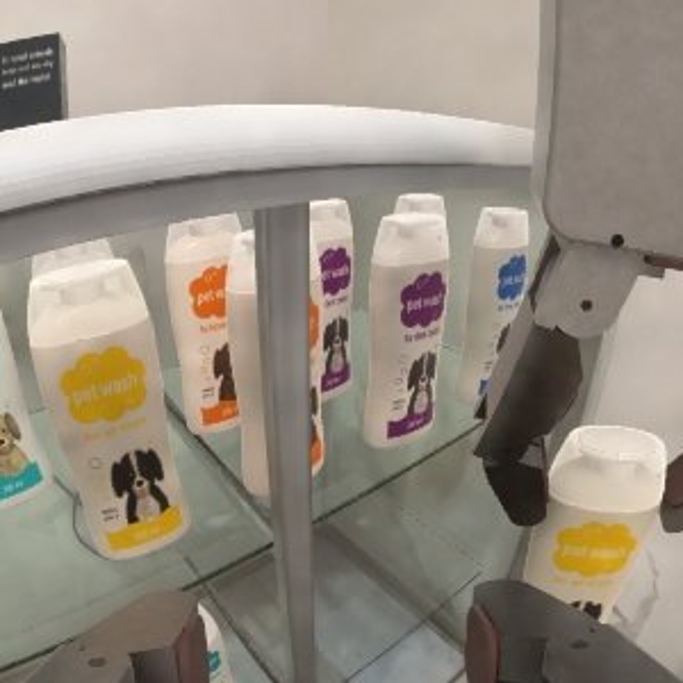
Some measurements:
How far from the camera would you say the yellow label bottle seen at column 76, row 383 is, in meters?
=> 0.236 m
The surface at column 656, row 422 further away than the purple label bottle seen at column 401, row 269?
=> Yes
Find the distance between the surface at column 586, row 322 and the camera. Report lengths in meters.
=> 0.173 m
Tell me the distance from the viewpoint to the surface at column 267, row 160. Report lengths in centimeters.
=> 16.4 cm
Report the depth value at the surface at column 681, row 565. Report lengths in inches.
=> 20.0 in
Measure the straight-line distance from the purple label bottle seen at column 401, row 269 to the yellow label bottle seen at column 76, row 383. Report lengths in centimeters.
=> 23.4 cm
